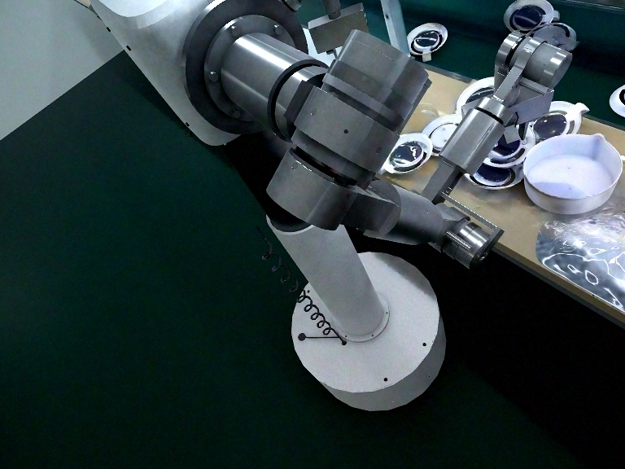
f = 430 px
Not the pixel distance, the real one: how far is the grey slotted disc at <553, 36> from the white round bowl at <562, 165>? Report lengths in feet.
about 1.5 ft

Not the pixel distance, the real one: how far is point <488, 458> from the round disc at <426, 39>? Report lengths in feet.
about 4.4 ft

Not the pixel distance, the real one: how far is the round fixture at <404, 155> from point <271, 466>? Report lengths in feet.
about 3.9 ft

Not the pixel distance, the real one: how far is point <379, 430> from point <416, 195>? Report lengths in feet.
about 3.9 ft

